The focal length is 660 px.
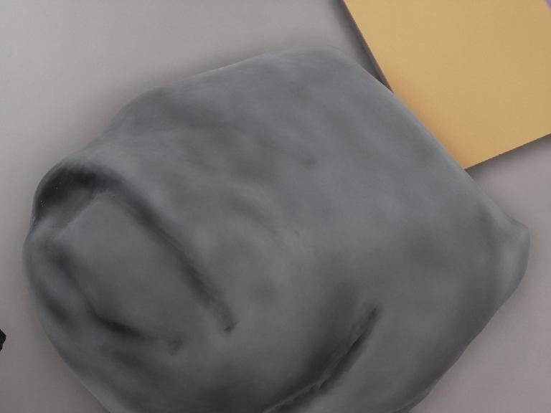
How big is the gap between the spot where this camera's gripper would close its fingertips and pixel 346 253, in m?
0.015

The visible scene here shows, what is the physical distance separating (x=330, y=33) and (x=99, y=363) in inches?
3.62

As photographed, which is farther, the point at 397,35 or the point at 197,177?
the point at 397,35

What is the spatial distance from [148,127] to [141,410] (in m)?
0.049

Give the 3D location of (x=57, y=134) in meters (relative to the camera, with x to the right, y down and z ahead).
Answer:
(-0.049, -0.016, 0.150)

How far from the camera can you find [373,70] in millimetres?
156

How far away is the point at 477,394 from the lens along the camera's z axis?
14.2cm

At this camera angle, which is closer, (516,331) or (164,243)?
(164,243)

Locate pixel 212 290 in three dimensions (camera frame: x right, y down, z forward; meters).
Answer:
(-0.010, 0.013, 0.104)

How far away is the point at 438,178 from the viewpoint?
12.1cm

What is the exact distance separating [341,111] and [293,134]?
11mm

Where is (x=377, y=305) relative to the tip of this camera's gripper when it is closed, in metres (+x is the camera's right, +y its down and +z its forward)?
(0.016, 0.004, 0.010)

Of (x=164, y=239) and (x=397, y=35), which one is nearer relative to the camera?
(x=164, y=239)

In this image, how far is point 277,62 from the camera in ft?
0.409

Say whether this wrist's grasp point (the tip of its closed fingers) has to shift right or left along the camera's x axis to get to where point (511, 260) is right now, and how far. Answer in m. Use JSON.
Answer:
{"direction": "right", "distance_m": 0.042}

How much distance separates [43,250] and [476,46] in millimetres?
104

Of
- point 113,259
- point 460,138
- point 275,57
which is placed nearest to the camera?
point 113,259

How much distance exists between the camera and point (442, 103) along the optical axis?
5.88 inches

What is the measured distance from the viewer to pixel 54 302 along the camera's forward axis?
0.112 metres

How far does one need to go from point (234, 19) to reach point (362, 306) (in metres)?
0.080

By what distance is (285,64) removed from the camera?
0.407 feet

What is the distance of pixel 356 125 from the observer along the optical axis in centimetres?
12.1

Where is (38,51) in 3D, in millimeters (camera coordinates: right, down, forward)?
(-55, -36, 154)

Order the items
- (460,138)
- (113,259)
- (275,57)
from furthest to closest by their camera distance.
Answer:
(460,138) → (275,57) → (113,259)

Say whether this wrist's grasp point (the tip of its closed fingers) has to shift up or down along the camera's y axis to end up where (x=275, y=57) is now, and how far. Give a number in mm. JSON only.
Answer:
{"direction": "up", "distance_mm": 41}

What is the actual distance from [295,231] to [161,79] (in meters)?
0.062

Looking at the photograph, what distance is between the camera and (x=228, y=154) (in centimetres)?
11.5
